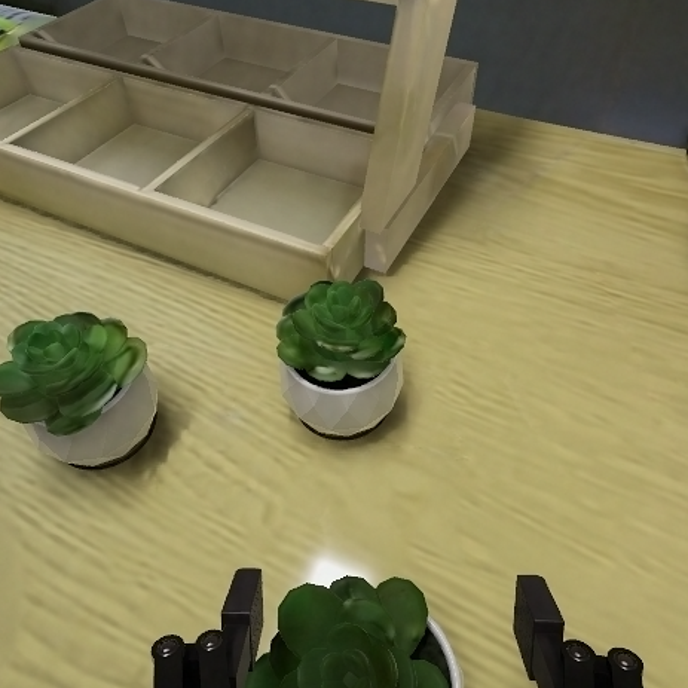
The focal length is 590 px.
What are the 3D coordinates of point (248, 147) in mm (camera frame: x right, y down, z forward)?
(-74, -153, 446)

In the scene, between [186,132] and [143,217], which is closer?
[143,217]

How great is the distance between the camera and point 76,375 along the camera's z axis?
0.863 ft

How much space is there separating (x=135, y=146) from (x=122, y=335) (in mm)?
260

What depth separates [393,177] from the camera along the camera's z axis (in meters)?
0.34

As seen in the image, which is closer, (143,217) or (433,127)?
(143,217)

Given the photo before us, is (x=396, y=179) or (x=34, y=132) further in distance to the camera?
(x=34, y=132)

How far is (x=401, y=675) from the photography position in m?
0.19

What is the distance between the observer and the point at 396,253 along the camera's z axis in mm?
391

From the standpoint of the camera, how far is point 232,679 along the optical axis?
0.14m

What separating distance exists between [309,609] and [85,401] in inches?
5.18

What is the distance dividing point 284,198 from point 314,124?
5.8 cm

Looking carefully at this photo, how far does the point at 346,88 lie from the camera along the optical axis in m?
0.53

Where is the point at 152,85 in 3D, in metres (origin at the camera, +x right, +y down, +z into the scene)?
(-0.157, -0.211, 0.462)

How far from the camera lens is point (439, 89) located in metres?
0.50

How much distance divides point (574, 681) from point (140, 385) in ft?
0.73

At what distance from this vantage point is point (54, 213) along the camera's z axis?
427 mm
